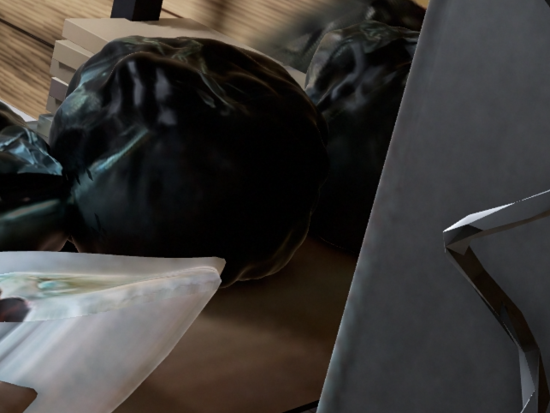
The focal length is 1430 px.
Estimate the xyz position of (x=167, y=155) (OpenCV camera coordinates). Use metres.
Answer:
(-0.112, -0.053, 1.486)

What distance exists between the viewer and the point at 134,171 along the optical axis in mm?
1502

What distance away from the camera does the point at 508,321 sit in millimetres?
374

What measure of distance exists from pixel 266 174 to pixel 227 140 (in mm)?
66

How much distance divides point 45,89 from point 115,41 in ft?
2.398

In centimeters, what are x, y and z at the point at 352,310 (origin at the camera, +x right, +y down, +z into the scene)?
(2.4, 3.3, 44.7)

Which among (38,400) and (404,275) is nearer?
(404,275)

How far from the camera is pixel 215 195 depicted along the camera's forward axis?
4.914 ft

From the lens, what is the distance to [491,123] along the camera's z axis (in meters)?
0.404

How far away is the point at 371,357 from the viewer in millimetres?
442

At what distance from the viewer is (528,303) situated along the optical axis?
1.323ft

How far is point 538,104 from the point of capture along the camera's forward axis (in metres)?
0.394

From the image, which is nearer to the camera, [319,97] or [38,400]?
[38,400]

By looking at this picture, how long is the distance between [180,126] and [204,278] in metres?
0.431

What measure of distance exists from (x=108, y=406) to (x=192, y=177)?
15.72 inches

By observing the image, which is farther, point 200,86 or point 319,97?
point 319,97

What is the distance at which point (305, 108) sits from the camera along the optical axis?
5.230 ft
